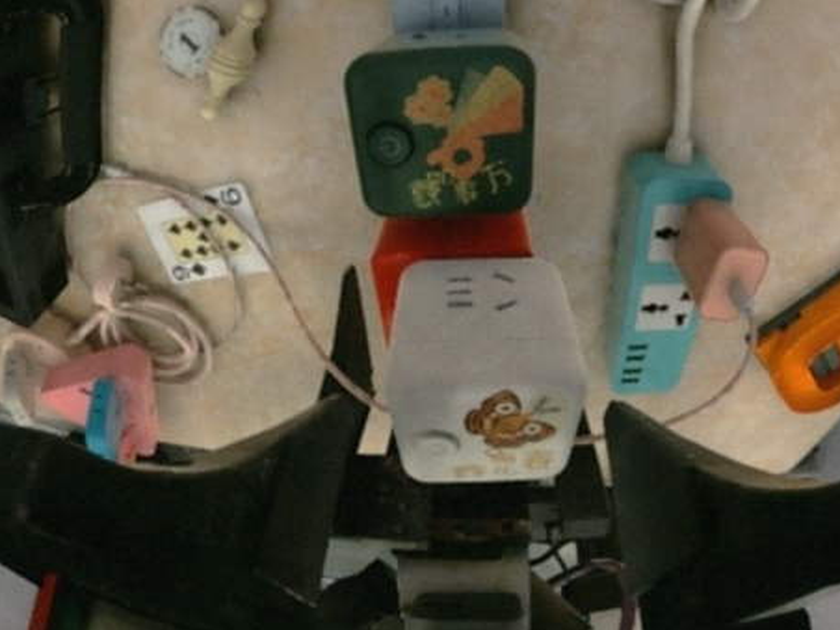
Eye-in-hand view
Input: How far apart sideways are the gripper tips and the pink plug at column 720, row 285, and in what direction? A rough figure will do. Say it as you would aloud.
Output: Right ten centimetres.
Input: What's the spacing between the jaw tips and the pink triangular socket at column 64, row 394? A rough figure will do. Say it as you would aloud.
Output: Thirty-eight centimetres.
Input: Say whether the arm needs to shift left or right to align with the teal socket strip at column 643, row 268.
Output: Right.
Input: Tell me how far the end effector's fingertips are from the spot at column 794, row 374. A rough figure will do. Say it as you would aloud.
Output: Thirty centimetres.
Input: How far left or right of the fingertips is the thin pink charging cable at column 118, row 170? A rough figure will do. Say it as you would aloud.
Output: Left twenty-two centimetres.
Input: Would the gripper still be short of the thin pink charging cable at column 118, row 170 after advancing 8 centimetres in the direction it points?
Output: Yes.
